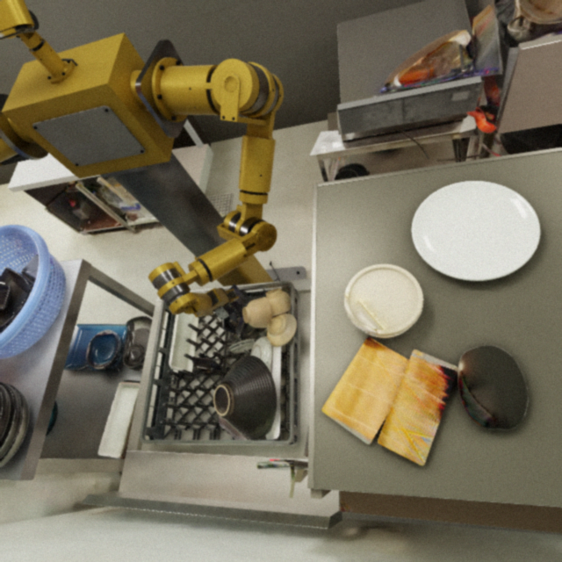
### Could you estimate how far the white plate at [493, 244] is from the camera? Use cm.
66.2 centimeters

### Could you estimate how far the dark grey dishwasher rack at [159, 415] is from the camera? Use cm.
125.2 centimeters

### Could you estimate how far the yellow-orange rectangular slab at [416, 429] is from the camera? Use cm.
57.2 centimeters

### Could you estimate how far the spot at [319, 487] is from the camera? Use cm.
59.0 centimeters

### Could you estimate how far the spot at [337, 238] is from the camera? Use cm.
76.5 centimeters

